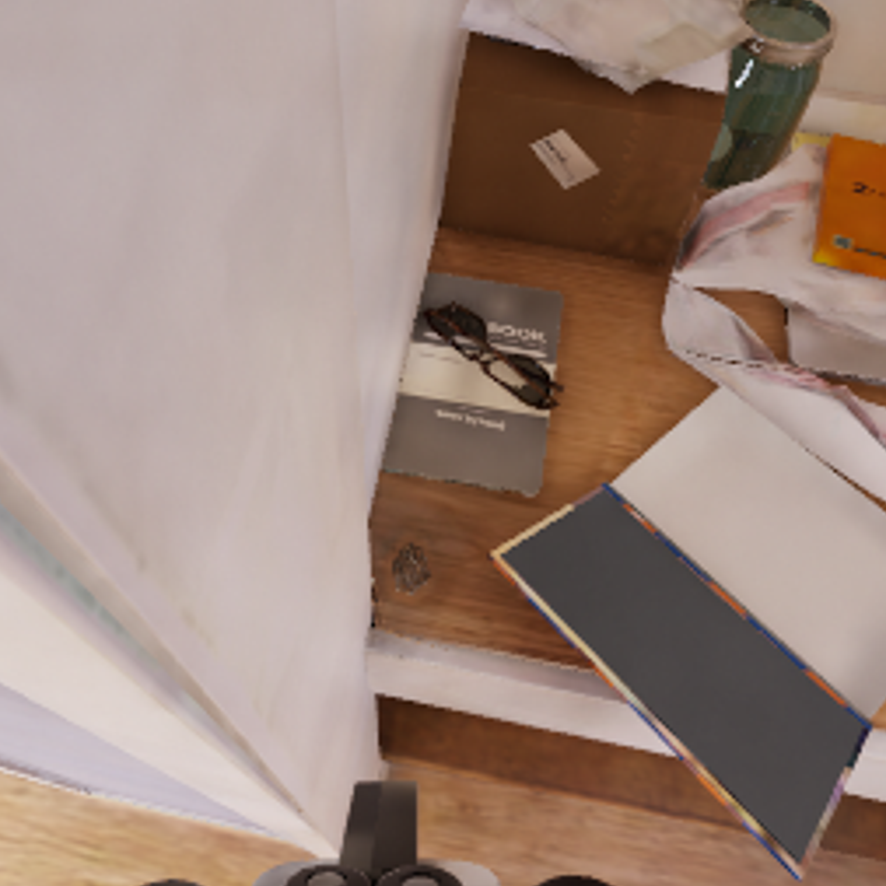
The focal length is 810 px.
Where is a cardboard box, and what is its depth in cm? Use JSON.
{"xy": [513, 110], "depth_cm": 65.4}
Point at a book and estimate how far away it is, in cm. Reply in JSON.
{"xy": [691, 558], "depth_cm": 58.3}
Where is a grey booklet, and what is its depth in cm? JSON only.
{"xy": [446, 411], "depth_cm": 67.6}
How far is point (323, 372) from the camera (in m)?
0.270
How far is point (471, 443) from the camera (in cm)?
66.1
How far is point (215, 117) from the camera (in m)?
0.144
